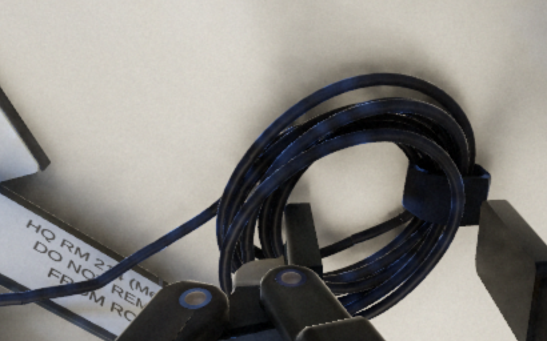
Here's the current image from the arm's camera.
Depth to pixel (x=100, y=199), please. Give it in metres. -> That's 0.225 metres.
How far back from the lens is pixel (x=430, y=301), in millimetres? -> 228 millimetres, roughly.
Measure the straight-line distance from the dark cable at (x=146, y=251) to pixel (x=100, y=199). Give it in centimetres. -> They're about 4.5 centimetres apart.
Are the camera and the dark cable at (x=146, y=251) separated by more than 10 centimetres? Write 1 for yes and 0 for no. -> 1
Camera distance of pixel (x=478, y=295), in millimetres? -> 222 millimetres.
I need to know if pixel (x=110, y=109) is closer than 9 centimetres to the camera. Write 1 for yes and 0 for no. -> 0
